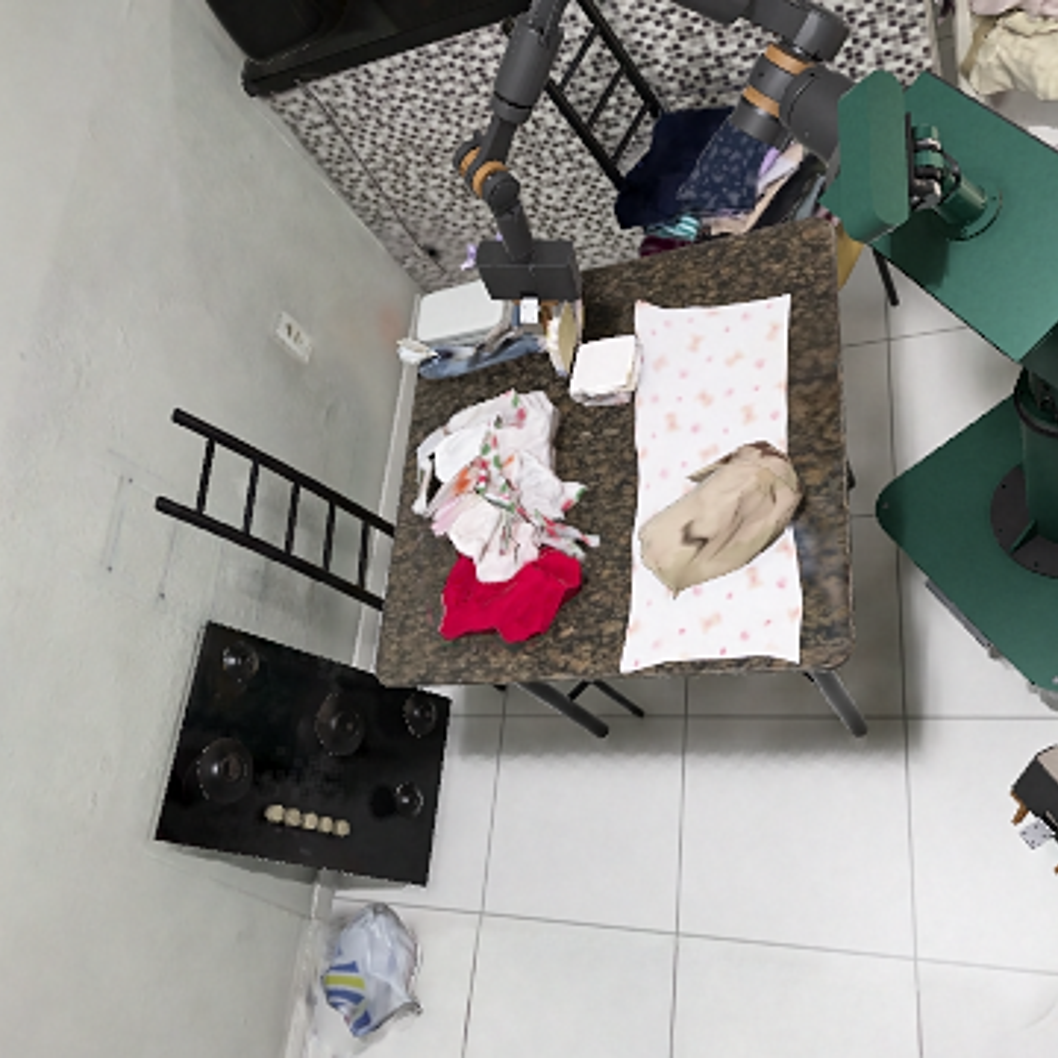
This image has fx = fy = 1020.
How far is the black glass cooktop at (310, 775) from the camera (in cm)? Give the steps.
Real span ~ 44.5 cm
Edges: (289, 863), (338, 661)
Span in pixels = sqrt((338 - 289)**2 + (863 - 661)**2) = 208 px
Depth = focal length * real span / span in pixels = 1020 * 44.5 / 208 = 218.2 cm
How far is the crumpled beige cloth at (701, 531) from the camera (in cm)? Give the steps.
Real span ~ 25.0 cm
Edges: (651, 569), (791, 464)
Span in pixels = sqrt((791 - 651)**2 + (569 - 464)**2) = 175 px
Depth = focal length * real span / span in pixels = 1020 * 25.0 / 175 = 145.7 cm
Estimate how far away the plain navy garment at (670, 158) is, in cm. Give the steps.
Real span ~ 25.0 cm
Edges: (633, 229), (697, 108)
Span in pixels = sqrt((697 - 633)**2 + (229 - 108)**2) = 137 px
Depth = focal length * real span / span in pixels = 1020 * 25.0 / 137 = 186.1 cm
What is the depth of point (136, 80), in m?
2.130
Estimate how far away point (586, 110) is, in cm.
234.1
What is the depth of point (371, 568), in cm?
273.3
